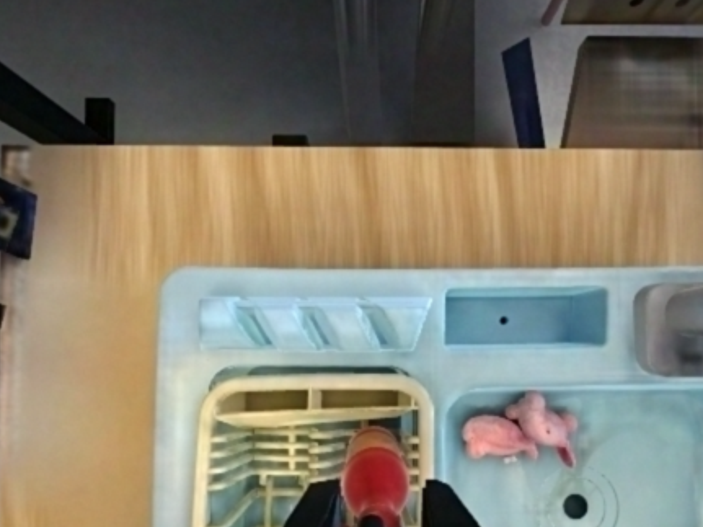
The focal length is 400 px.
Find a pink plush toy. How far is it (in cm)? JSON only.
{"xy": [478, 436], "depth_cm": 26.9}
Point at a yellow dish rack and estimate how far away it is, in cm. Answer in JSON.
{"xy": [294, 397], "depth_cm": 25.9}
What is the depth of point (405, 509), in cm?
23.9
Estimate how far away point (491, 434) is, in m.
0.266
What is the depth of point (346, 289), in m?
0.228
